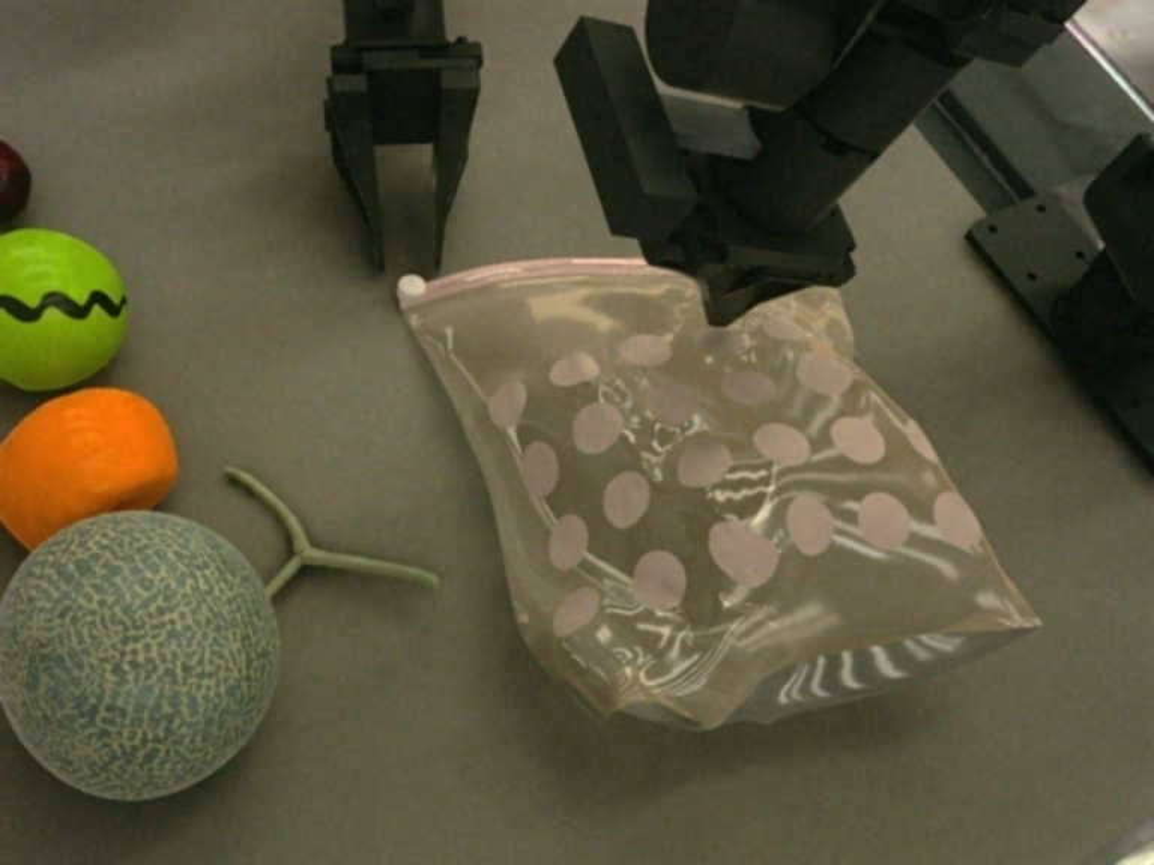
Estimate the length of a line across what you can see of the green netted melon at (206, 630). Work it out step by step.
Real span ≈ 10.8 cm
Endpoints: (109, 513), (268, 705)
Apparent span = sqrt((268 - 109)^2 + (705 - 513)^2) = 249 px
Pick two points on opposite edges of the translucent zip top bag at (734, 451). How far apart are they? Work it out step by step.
Real span ≈ 20.1 cm
Endpoints: (500, 538), (887, 396)
Apparent span = sqrt((887 - 500)^2 + (538 - 396)^2) = 412 px
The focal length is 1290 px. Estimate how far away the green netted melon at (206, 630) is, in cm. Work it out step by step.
Depth = focal length * real span / apparent span = 1290 * 10.8 / 249 = 56.0 cm
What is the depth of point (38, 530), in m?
0.613
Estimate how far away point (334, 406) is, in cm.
71.4
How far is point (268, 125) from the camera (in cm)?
80.3
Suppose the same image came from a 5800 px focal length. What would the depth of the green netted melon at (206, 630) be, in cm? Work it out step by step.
Depth = focal length * real span / apparent span = 5800 * 10.8 / 249 = 251.6 cm
